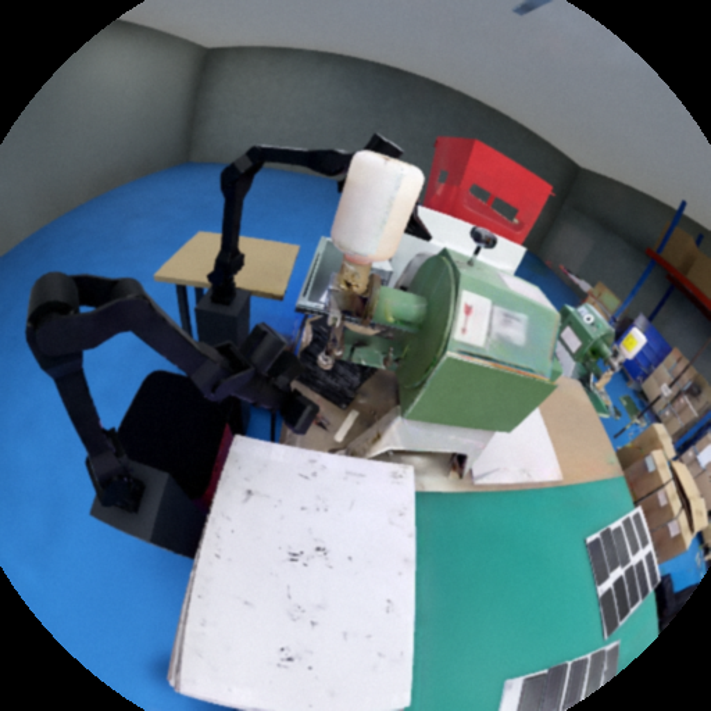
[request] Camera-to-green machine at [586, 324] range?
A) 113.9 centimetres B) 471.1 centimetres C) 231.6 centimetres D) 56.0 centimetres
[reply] A) 113.9 centimetres
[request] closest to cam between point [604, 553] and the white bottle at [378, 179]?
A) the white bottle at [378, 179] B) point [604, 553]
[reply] A) the white bottle at [378, 179]
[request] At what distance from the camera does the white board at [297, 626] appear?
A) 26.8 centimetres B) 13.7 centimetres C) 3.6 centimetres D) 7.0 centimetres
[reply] A) 26.8 centimetres
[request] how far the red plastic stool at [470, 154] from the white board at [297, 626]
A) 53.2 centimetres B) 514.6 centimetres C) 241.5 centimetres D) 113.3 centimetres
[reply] D) 113.3 centimetres
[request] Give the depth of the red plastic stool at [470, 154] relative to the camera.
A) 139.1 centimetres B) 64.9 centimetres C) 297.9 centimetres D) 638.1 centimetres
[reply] B) 64.9 centimetres
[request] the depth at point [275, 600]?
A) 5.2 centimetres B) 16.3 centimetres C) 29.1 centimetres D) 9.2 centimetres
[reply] C) 29.1 centimetres
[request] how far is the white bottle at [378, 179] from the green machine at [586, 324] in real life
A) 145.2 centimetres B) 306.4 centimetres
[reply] A) 145.2 centimetres
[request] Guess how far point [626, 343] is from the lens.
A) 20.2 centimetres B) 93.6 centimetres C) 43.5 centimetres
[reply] B) 93.6 centimetres
